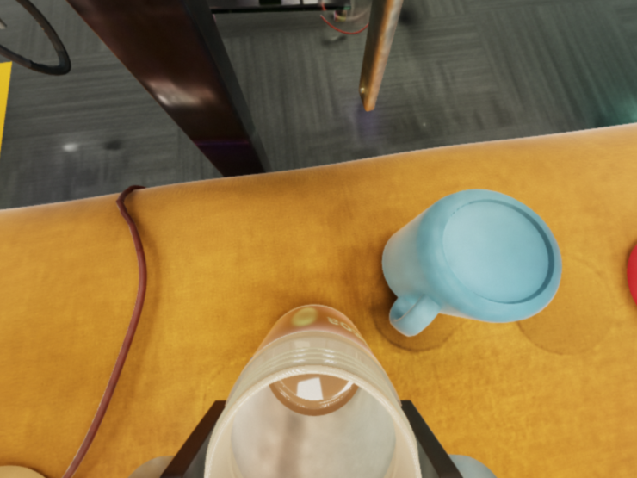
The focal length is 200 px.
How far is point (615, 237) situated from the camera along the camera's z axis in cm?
20.8

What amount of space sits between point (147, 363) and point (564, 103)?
138.7cm

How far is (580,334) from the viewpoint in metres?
0.19

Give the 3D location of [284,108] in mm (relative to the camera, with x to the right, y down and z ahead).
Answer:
(-132, -482, 750)

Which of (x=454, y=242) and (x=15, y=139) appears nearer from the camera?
(x=454, y=242)

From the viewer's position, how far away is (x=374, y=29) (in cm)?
9.3

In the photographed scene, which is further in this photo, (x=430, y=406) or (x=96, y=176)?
(x=96, y=176)

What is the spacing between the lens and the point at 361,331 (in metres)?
0.19

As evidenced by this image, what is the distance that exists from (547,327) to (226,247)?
31.1cm

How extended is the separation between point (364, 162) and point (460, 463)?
0.847ft

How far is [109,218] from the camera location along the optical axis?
218mm

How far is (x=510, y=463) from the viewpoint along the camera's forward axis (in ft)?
0.59

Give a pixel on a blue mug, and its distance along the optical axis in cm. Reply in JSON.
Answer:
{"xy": [512, 261], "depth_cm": 11.9}

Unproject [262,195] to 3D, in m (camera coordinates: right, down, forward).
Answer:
(-0.064, -0.048, 0.225)

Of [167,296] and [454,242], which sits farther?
[167,296]

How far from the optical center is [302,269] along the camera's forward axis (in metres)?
0.20

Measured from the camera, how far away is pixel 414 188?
0.23 m

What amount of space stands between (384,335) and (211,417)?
14.8cm
